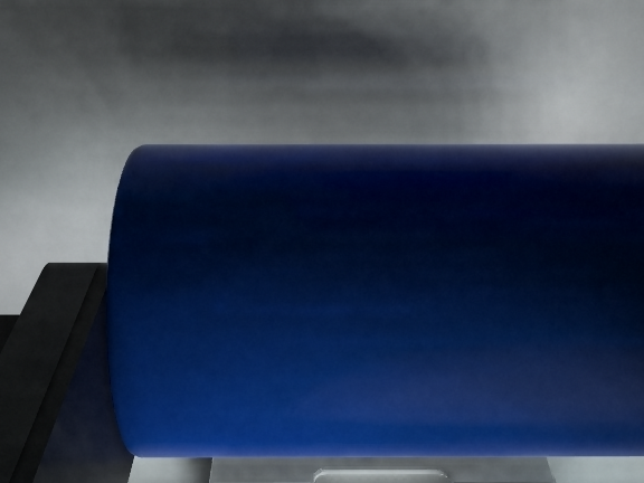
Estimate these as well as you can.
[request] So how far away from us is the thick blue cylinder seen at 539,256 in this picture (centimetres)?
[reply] 8.4 centimetres.
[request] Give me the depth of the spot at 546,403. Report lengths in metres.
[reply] 0.085 metres.
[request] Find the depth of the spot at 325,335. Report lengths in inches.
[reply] 3.3 inches.
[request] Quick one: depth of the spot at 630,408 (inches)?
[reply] 3.4 inches.
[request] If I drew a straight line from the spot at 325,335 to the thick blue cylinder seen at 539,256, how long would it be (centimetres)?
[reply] 2.1 centimetres.
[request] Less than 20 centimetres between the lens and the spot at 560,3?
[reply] Yes.
